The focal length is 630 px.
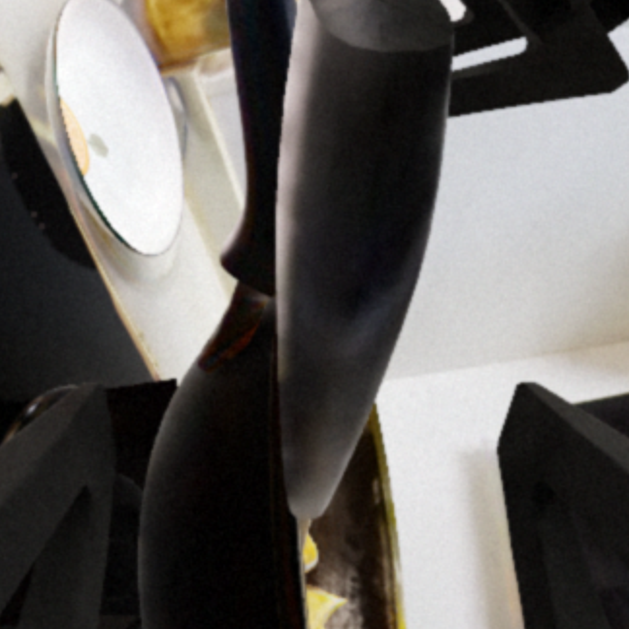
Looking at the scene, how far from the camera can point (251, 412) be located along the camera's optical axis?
0.635 feet

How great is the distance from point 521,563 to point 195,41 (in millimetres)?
531

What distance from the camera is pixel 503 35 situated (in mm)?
198

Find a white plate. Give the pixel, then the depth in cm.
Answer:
(140, 193), 48.3 cm

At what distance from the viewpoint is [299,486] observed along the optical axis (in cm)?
12.5

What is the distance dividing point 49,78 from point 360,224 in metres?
0.346

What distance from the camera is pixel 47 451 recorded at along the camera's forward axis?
6.1 centimetres

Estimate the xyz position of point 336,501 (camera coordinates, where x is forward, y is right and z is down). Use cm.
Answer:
(44.8, 1.7, 13.7)

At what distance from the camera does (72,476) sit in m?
0.069

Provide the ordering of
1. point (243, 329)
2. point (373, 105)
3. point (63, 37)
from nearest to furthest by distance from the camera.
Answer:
point (373, 105) < point (243, 329) < point (63, 37)

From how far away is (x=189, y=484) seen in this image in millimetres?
197

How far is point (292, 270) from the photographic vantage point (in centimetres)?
6.7

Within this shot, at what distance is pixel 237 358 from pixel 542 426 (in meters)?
0.152

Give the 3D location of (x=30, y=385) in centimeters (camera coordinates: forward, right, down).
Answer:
(29.9, -14.6, 3.6)

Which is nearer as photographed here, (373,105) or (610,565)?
(373,105)

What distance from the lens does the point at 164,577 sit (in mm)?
192

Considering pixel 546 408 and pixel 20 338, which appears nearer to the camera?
pixel 546 408

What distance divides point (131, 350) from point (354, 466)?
18.2cm
